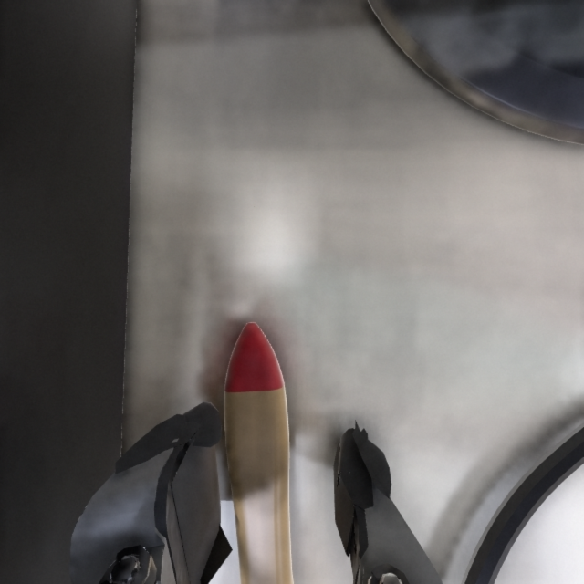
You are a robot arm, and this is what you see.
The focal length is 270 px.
Query: How far does the hand need to go straight ahead to be even with the point at x=250, y=151? (Unit: centimetres) Use a full sentence.
Result: The point at x=250, y=151 lies ahead of the gripper tips, along the gripper axis, by 5 cm.
Query: The gripper needs to line up with the point at x=360, y=347; what side-to-side move does that take? (Unit: centimetres) Use a full sentence.
Result: The arm's lateral step to align the jaws with the point at x=360, y=347 is 3 cm to the right.
Query: I need to center on the point at x=250, y=151. Shift left or right? Use a full sentence.
Result: To line up with the point at x=250, y=151, the gripper must shift left.
